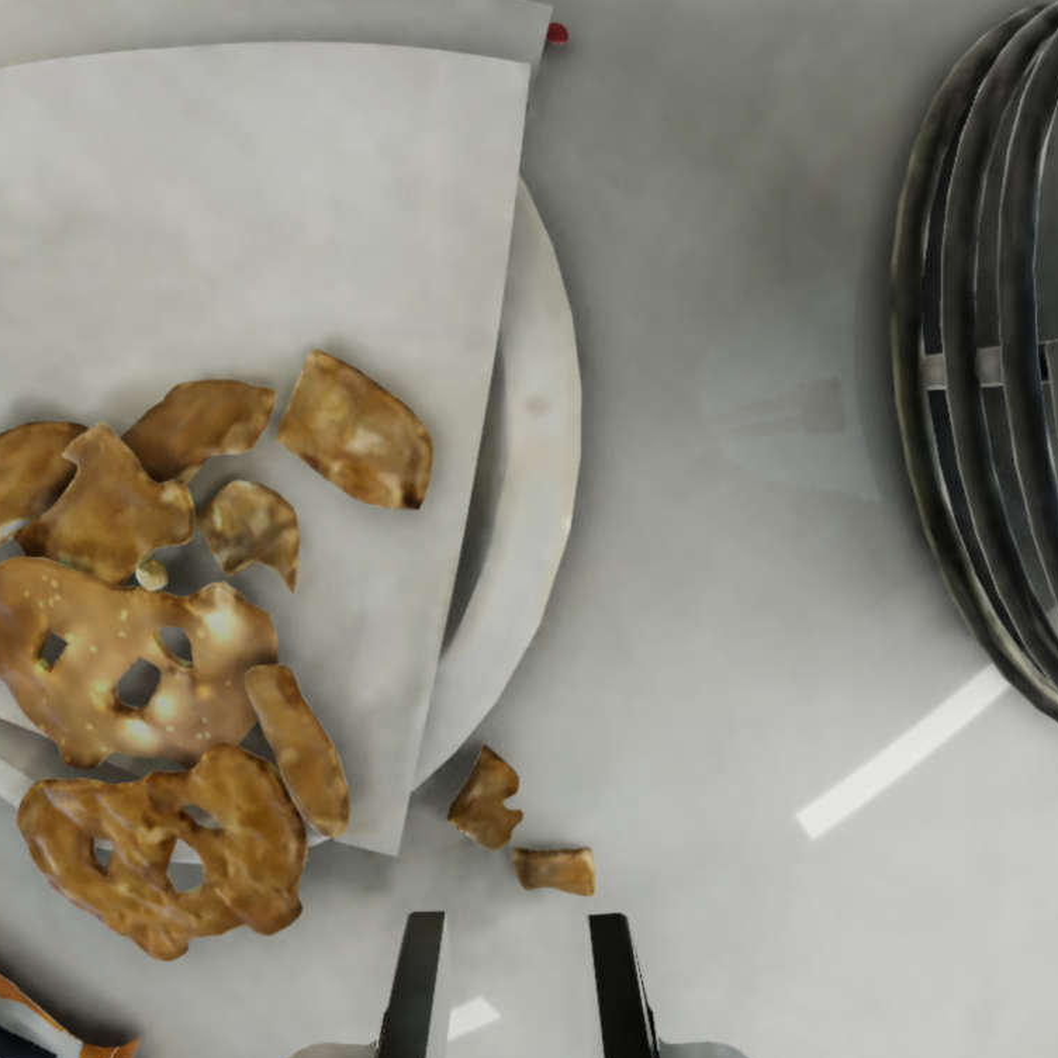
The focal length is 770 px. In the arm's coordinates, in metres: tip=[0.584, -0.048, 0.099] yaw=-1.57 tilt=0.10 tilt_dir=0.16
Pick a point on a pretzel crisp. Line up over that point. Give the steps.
Pretzel crisp: pixel (221, 615)
Spot straight below the gripper: (520, 892)
Offset right in the image ≈ -0.043 m
Offset up in the image ≈ 0.058 m
Image right, in the arm's axes = (cos(yaw), sin(yaw)) = (cos(-1.57), sin(-1.57)) = (0.001, -1.000)
Image up, in the arm's axes = (-sin(yaw), cos(yaw)) = (1.000, 0.001)
Move = offset right * image right + offset up * image up = -0.043 * (0.001, -1.000) + 0.058 * (1.000, 0.001) = (0.058, 0.043) m
Goal = tip + move = (0.584, -0.048) + (0.058, 0.043) = (0.642, -0.005) m
Length of the move = sqrt(0.058^2 + 0.043^2) = 0.072 m
Already lined up (within 0.02 m)? 0.072 >= 0.02, so no
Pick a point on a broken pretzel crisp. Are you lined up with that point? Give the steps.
Broken pretzel crisp: pixel (113, 511)
Spot straight below the gripper: (520, 892)
Offset right in the image ≈ -0.063 m
Offset up in the image ≈ 0.073 m
Image right, in the arm's axes = (cos(yaw), sin(yaw)) = (cos(-1.57), sin(-1.57)) = (0.001, -1.000)
Image up, in the arm's axes = (-sin(yaw), cos(yaw)) = (1.000, 0.001)
Move = offset right * image right + offset up * image up = -0.063 * (0.001, -1.000) + 0.073 * (1.000, 0.001) = (0.073, 0.063) m
Goal = tip + move = (0.584, -0.048) + (0.073, 0.063) = (0.657, 0.015) m
Length of the move = sqrt(0.073^2 + 0.063^2) = 0.096 m
Lined up (within 0.02 m)? 0.096 >= 0.02, so no
